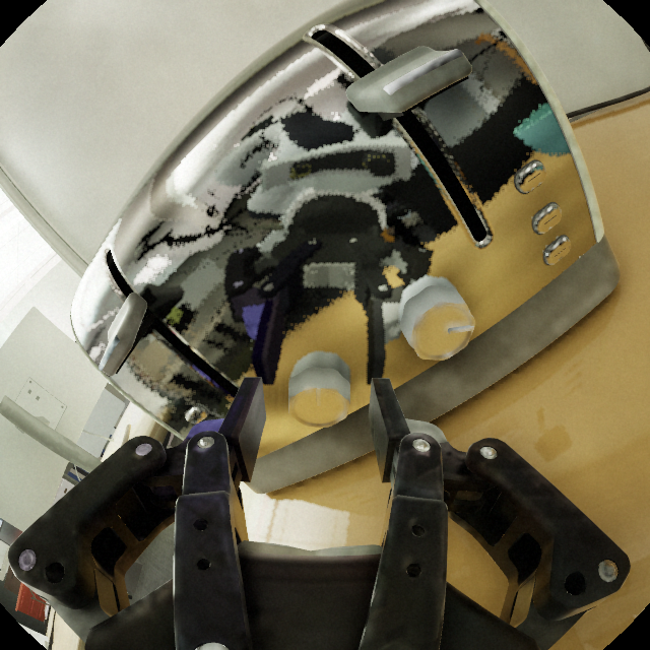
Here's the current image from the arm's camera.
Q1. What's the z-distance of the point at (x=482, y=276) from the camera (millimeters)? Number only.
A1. 100

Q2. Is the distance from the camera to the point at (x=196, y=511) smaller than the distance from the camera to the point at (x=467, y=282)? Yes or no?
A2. yes

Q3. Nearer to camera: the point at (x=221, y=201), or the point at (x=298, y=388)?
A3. point at (x=221, y=201)

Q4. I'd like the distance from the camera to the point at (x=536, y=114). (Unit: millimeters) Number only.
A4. 66

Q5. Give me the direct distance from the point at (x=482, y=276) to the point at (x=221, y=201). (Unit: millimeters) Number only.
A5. 97

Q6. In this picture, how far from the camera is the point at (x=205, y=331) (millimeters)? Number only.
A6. 111

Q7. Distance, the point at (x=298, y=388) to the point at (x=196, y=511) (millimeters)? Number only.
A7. 71

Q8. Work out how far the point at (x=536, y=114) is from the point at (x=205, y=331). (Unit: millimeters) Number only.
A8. 152

